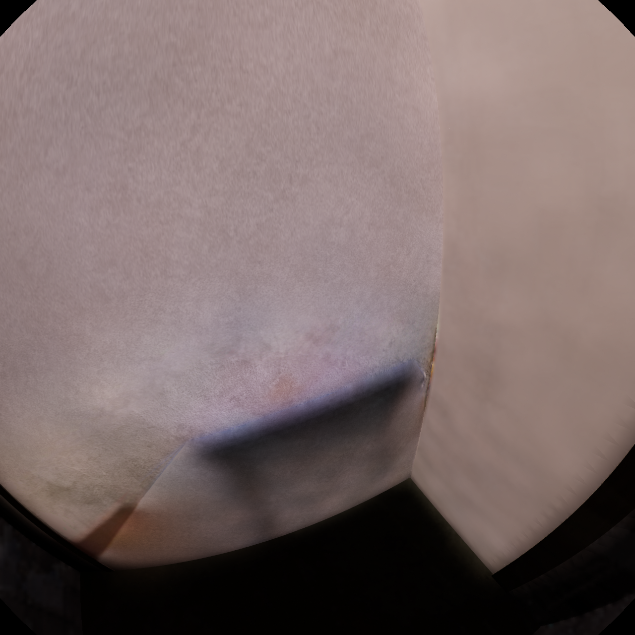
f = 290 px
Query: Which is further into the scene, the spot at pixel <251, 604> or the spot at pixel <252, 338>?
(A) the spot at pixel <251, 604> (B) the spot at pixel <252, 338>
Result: (A)
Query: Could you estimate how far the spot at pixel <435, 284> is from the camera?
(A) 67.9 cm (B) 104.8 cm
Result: (A)
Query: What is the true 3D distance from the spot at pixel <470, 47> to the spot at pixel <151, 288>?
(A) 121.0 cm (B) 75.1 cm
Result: (B)
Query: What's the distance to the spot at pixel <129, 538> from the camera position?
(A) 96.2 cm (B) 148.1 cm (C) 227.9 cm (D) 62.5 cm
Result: (D)
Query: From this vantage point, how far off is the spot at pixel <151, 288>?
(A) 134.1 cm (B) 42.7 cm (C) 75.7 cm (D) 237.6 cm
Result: (B)
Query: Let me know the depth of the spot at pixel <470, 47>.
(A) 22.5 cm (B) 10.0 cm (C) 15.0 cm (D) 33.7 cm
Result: (D)
